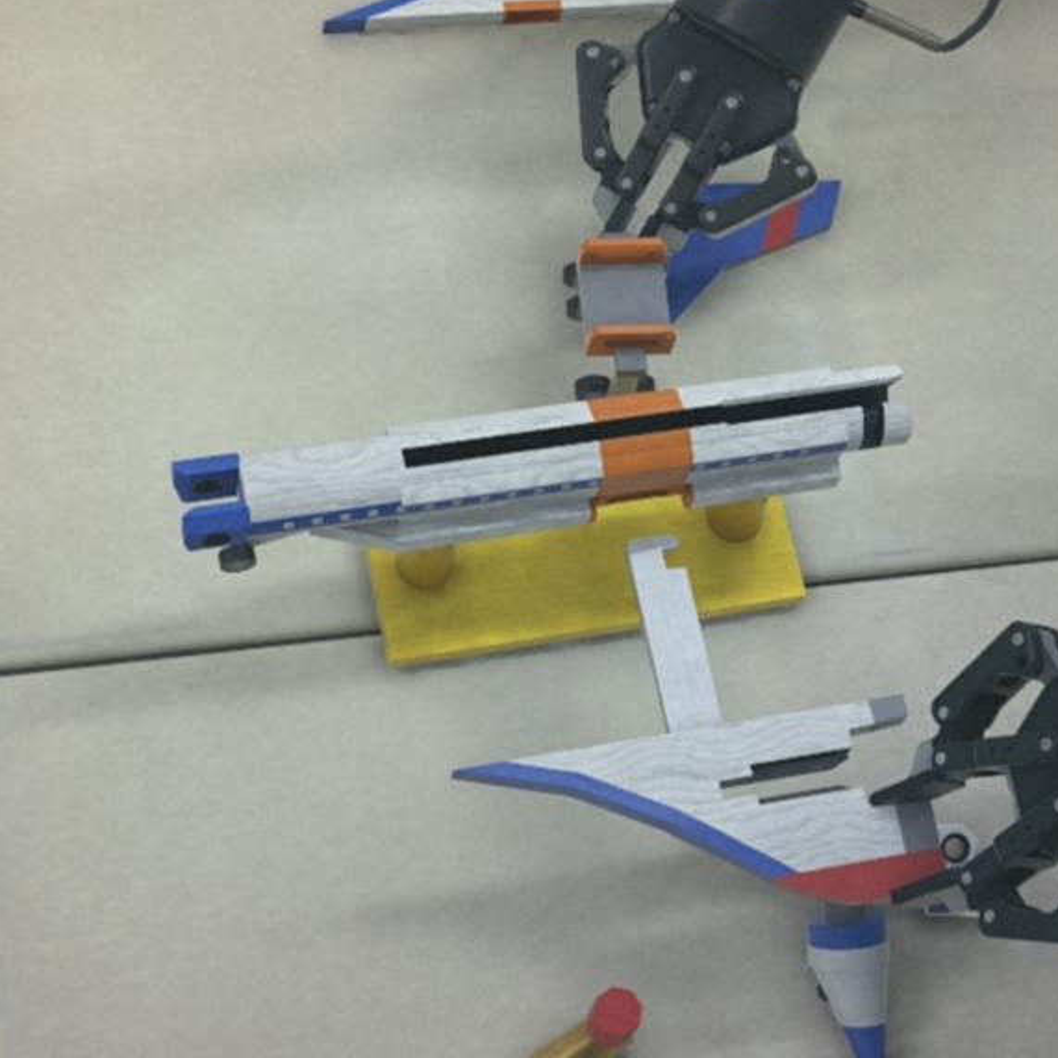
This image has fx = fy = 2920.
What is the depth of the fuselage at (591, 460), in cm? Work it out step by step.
Actual size ≈ 32.1 cm
Edges: (181, 522), (913, 412)
Size in the image = √((913 − 181)² + (522 − 412)²) = 740 px
Distance = focal length × actual size / size in the image = 2920 × 32.1 / 740 = 126.7 cm
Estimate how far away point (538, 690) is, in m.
1.349
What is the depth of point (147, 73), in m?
1.445
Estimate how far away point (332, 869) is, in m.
1.298
